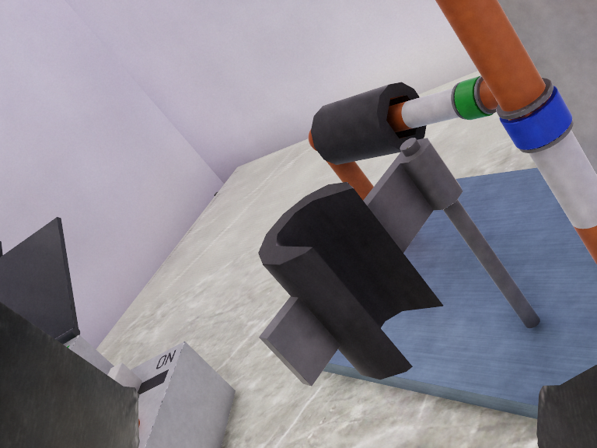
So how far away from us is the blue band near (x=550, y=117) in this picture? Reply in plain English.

In camera coordinates, the blue band near (x=550, y=117) has a depth of 215 millimeters.

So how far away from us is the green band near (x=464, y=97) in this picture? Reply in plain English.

In camera coordinates, the green band near (x=464, y=97) has a depth of 331 millimeters.

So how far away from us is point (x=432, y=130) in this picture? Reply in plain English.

In camera coordinates, point (x=432, y=130) has a depth of 595 millimeters.

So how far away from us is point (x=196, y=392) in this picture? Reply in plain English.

In camera coordinates, point (x=196, y=392) has a depth of 431 millimeters.

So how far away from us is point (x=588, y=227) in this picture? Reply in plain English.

In camera coordinates, point (x=588, y=227) has a depth of 238 millimeters.

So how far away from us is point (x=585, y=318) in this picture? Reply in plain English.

In camera coordinates, point (x=585, y=318) has a depth of 300 millimeters.

